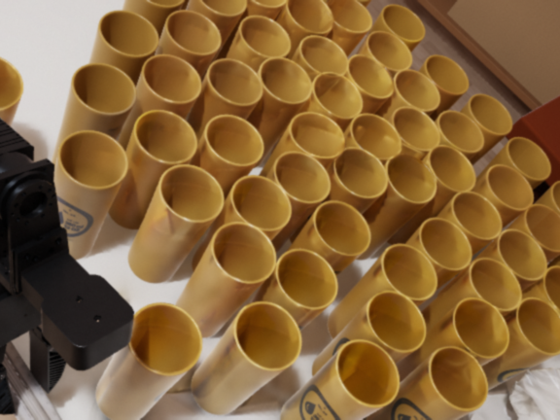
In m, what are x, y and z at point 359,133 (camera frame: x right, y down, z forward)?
(0.094, -0.091, 0.929)

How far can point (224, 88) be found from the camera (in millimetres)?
893

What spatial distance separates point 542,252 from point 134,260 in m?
0.461

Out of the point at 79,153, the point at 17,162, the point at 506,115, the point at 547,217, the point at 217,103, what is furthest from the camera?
the point at 506,115

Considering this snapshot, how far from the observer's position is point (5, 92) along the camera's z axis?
0.756 meters

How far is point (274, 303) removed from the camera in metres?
0.712

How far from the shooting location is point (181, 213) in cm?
81.0

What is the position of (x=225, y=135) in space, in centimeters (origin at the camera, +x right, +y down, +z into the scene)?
(-5.9, -8.0, 83.8)

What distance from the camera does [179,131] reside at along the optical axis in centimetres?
79.6

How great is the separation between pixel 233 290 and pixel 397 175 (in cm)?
29.0

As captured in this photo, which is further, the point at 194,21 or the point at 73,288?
the point at 194,21

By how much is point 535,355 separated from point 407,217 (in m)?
0.199

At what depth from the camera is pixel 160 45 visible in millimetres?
862

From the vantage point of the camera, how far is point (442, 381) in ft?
2.651

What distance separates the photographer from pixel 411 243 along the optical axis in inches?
33.45

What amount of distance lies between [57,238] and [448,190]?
51.0 cm

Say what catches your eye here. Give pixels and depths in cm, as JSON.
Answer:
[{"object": "gold cup", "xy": [373, 379], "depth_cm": 75.4}]

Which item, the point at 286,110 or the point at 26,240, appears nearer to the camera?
the point at 26,240
